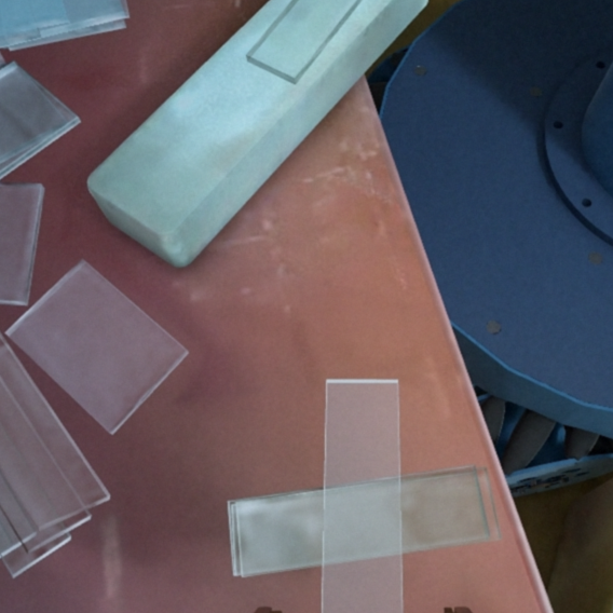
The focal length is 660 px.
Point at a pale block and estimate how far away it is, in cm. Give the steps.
Pixel: (214, 145)
Edge pixels: (226, 43), (312, 129)
Size in the image = √((312 - 226)² + (129 - 43)²) = 122 px
Real size ≈ 5.2 cm
Depth = focal length · real size / size in the image = 660 · 5.2 / 122 = 28.1 cm
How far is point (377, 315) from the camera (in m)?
0.277
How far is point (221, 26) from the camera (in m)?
0.334
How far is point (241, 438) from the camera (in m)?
0.258
